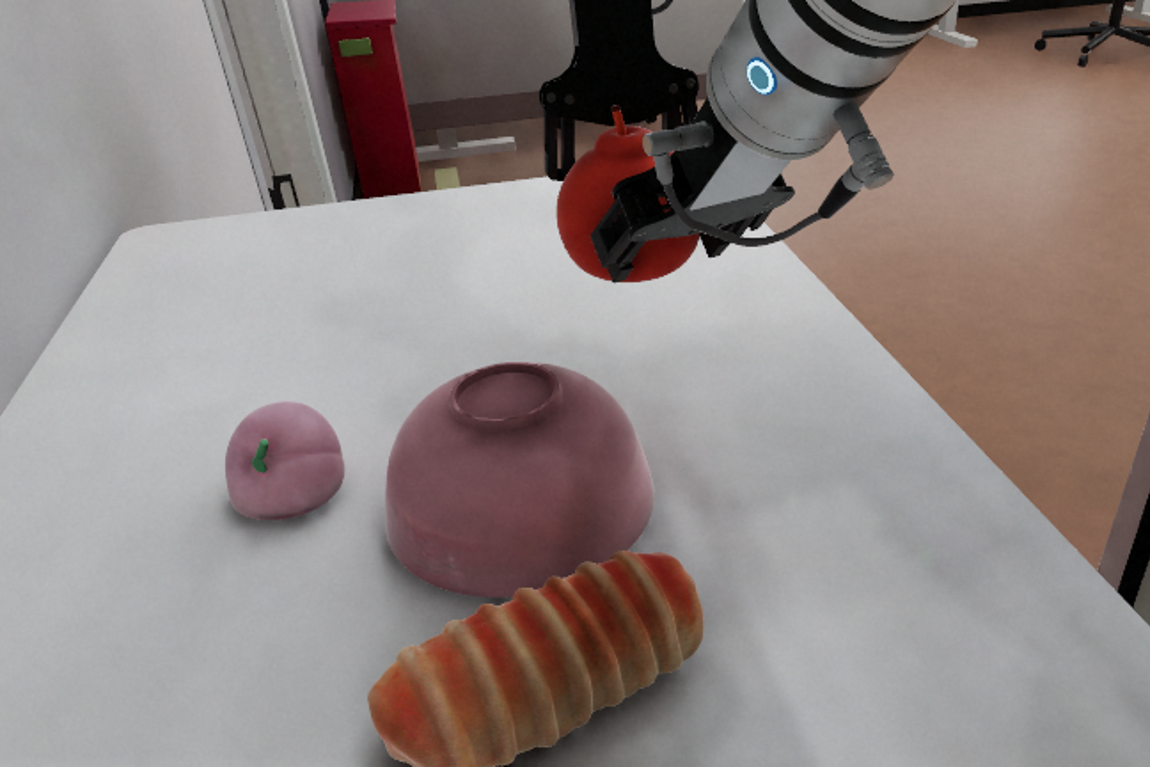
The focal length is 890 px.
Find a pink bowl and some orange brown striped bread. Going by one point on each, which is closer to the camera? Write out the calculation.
Pink bowl: pixel (503, 473), depth ≈ 42.7 cm
Orange brown striped bread: pixel (586, 666), depth ≈ 36.1 cm
Comparison: 36.1 < 42.7
Answer: orange brown striped bread
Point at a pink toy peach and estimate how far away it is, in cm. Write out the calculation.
Pixel: (302, 471)
Edge pixels: (225, 460), (344, 460)
Apparent size = 344 - 225 = 119 px
Physical size ≈ 6.4 cm
Depth = focal length × physical size / apparent size = 890 × 6.4 / 119 = 47.9 cm
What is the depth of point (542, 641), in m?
0.364
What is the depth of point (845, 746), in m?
0.363
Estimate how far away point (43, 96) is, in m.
0.750
